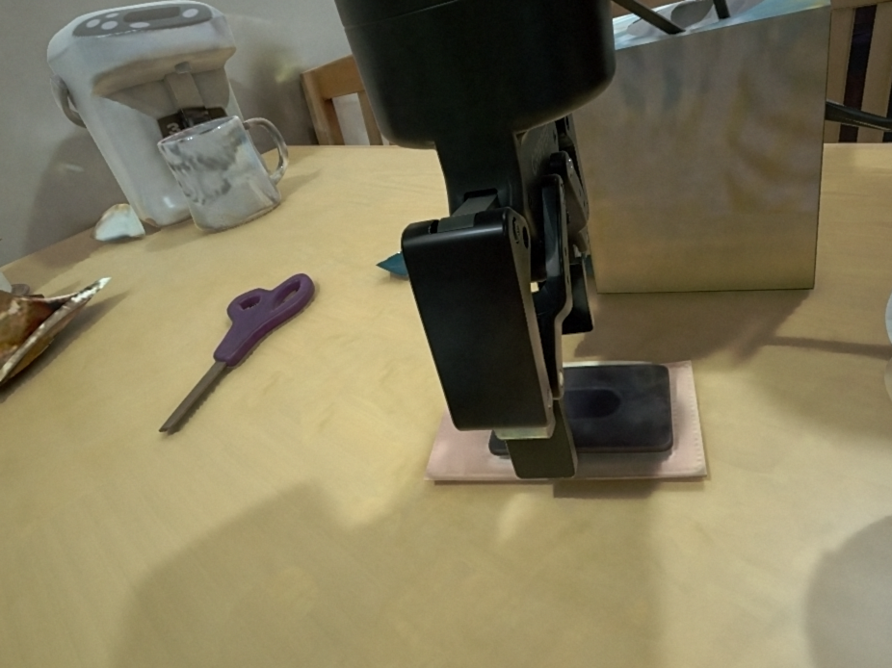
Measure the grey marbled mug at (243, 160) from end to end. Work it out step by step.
Actual size ≈ 13.8 cm
Edges: (182, 191), (285, 141)
Size in pixels = √((285 − 182)² + (191 − 141)²) = 114 px
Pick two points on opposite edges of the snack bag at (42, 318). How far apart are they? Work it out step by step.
Actual size ≈ 4.9 cm
Edges: (15, 293), (58, 333)
Size in pixels = √((58 − 15)² + (333 − 293)²) = 59 px
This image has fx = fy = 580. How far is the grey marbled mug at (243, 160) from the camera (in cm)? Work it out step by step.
Depth = focal length × actual size ÷ size in pixels = 580 × 13.8 ÷ 114 = 70.2 cm
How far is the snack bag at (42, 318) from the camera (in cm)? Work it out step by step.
Depth = focal length × actual size ÷ size in pixels = 580 × 4.9 ÷ 59 = 48.2 cm
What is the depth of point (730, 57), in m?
0.248
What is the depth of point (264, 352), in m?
0.395
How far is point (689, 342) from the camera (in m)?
0.287
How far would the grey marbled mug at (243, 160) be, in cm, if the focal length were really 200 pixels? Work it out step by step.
Depth = focal length × actual size ÷ size in pixels = 200 × 13.8 ÷ 114 = 24.2 cm
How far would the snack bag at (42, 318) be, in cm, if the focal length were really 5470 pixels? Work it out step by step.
Depth = focal length × actual size ÷ size in pixels = 5470 × 4.9 ÷ 59 = 454.3 cm
